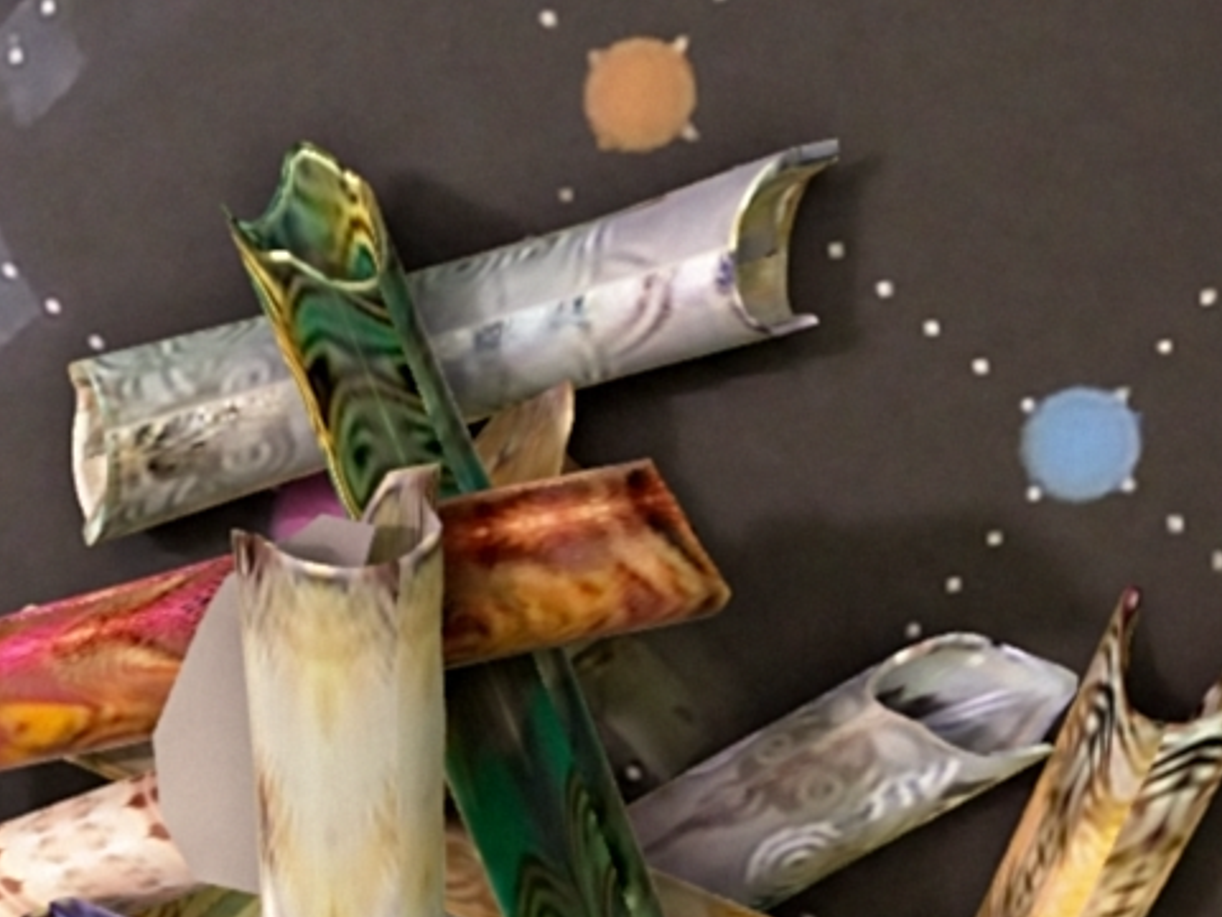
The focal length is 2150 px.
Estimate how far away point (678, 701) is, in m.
0.284
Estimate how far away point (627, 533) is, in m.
0.215
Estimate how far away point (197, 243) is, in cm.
28.3
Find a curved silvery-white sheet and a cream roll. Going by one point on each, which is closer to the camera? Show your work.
Curved silvery-white sheet: pixel (655, 284), depth: about 25.2 cm
Cream roll: pixel (322, 783), depth: about 20.8 cm
Depths: 20.8 < 25.2
Answer: cream roll
